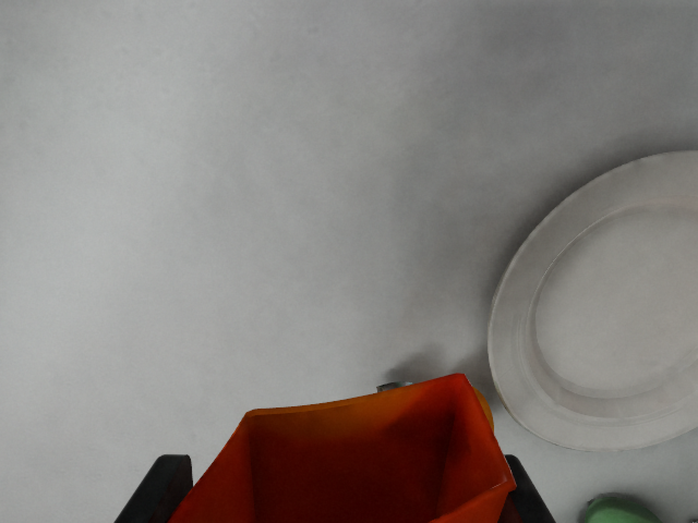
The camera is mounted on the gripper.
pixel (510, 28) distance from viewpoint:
0.18 m
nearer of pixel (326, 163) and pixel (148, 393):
Pixel (326, 163)
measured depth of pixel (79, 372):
0.21 m
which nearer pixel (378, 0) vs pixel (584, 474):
Pixel (378, 0)
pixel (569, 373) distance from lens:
0.24 m
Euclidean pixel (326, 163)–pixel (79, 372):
0.15 m
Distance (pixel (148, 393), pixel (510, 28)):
0.23 m
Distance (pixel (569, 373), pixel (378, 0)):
0.20 m
